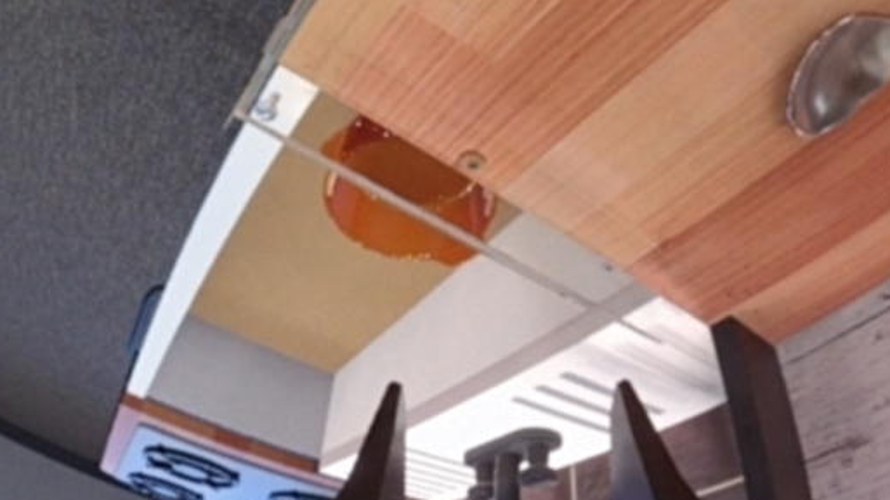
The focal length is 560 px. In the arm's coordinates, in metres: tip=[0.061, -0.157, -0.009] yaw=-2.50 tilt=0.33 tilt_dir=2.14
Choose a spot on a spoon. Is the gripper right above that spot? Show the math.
Spoon: pixel (830, 59)
Going straight down, the gripper lands at: (507, 173)
Offset right in the picture ≈ 0.088 m
Offset up in the picture ≈ 0.049 m
Picture right, in the arm's axes = (cos(yaw), sin(yaw)) = (cos(-2.50), sin(-2.50)) = (-0.801, -0.598)
Picture up, in the arm's axes = (-sin(yaw), cos(yaw)) = (0.598, -0.801)
Move = offset right × picture right + offset up × picture up = 0.088 × (-0.801, -0.598) + 0.049 × (0.598, -0.801) = (-0.041, -0.092) m
Goal = tip + move = (0.061, -0.157) + (-0.041, -0.092) = (0.020, -0.249) m
Length of the move = √((-0.041)² + (-0.092)²) = 0.101 m
Lined up (within 0.02 m)? 0.101 ≥ 0.02, so no
